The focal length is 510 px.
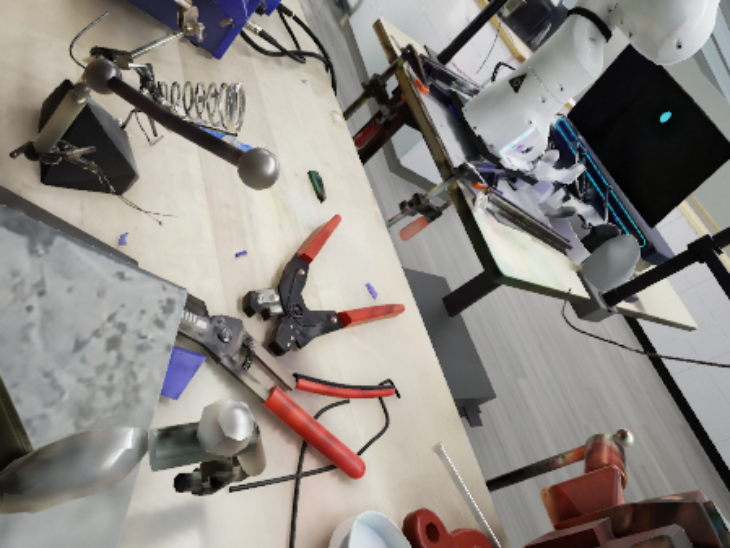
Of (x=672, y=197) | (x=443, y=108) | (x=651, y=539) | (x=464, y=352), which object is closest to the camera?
(x=651, y=539)

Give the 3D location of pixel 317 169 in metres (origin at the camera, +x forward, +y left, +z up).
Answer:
(0.532, 0.050, 0.110)

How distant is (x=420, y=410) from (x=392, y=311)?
88 mm

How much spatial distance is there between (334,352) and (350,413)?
50mm

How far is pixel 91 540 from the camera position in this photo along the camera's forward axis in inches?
7.90

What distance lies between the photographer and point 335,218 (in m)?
0.476

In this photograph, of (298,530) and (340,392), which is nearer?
(298,530)

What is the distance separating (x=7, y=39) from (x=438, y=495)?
0.452 metres

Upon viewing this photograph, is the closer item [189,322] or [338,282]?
[189,322]

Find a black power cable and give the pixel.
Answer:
(306, 52)

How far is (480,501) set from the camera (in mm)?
426

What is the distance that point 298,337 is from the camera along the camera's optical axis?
0.371 m

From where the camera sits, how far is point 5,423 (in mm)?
117

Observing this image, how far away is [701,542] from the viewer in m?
0.312

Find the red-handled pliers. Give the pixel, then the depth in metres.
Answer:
(298, 314), 0.380 metres

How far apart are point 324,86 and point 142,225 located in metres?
0.397

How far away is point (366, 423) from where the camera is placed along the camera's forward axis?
1.255 feet

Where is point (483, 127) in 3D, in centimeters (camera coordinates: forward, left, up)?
(95.9, -22.4, 27.7)

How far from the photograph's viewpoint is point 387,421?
395mm
